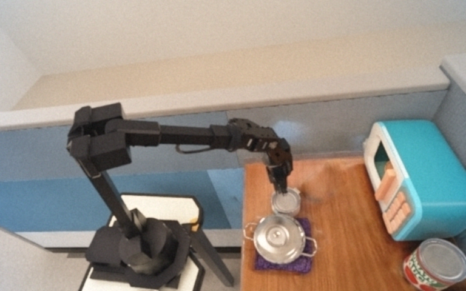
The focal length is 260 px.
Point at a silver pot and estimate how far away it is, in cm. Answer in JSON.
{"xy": [290, 218], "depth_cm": 55.0}
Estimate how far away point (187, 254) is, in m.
0.563
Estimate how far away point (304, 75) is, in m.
2.107
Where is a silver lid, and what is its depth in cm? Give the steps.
Pixel: (274, 247)
Opposite edges: (254, 239), (301, 239)
Size in the image = 301 - 254 = 47 px
Physical size ≈ 9.5 cm
Distance from the camera = focal length × physical size / size in the image = 260 × 9.5 / 47 = 52.6 cm
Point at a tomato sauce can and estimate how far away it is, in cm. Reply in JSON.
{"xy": [432, 269], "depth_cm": 40.8}
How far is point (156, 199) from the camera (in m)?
0.698
